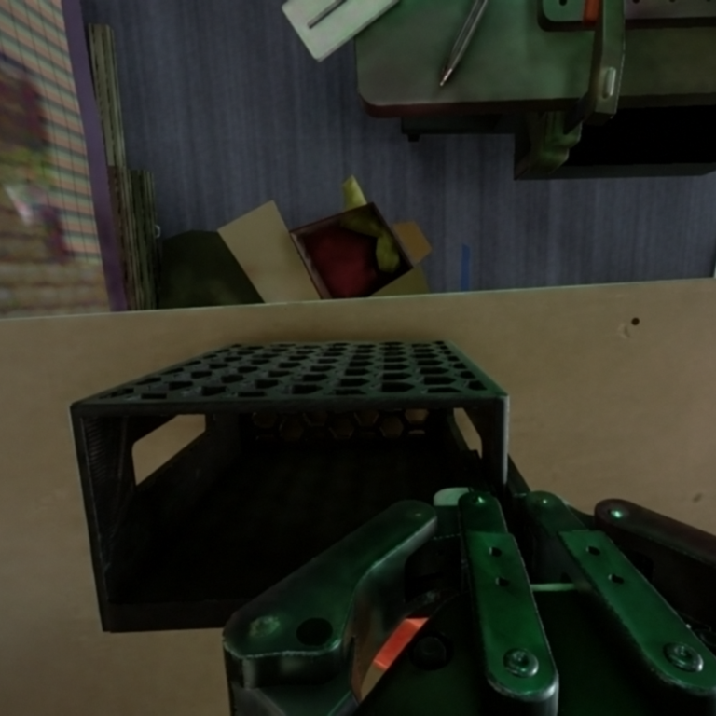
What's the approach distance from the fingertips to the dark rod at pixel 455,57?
Close to 18 cm.
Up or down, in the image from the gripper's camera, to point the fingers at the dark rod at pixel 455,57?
Up, in the camera frame.
